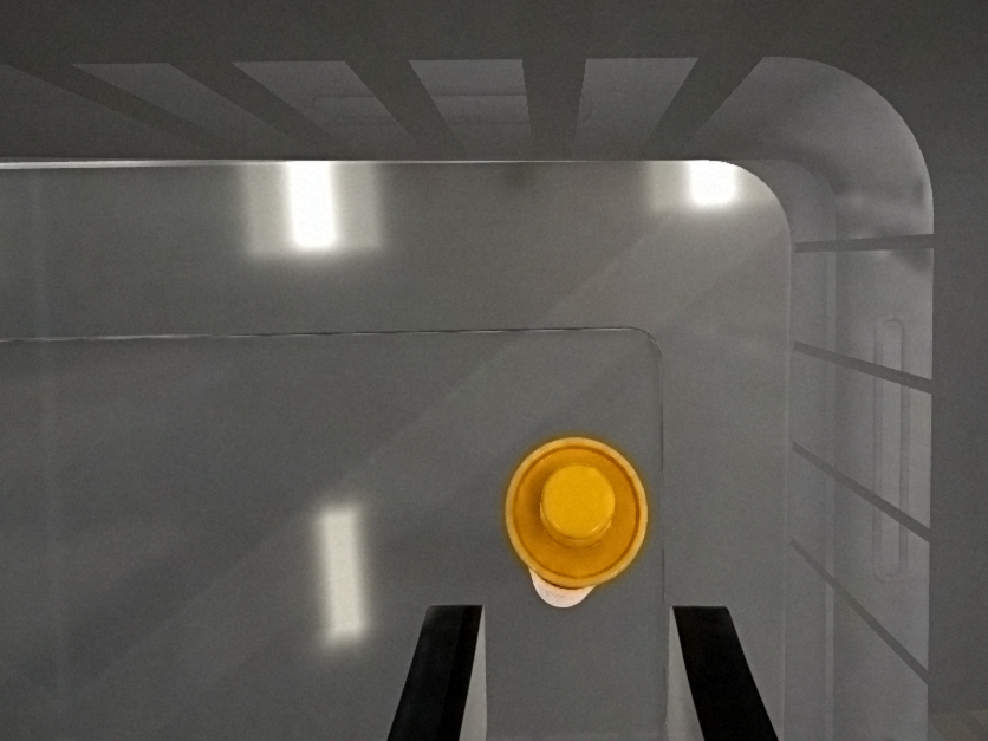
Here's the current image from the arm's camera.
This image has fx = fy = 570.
> How far off is the spot at pixel (28, 161) from the hand's fingertips in centimetres?
about 21.9 cm
> how far left right up down to get on the spot at pixel (123, 158)
(in centimetres)
left 13.9 cm, up 7.2 cm
> how much left or right till im lined up with the spot at pixel (12, 157)
(in centimetres)
left 17.2 cm
> Robot, how far up or down in your own frame do you need to shift to line up with the spot at pixel (12, 157) in centimetres?
up 7.2 cm
> Tool tip moves 24 cm along its heading. Still short of the spot at pixel (123, 158) afterwards?
no
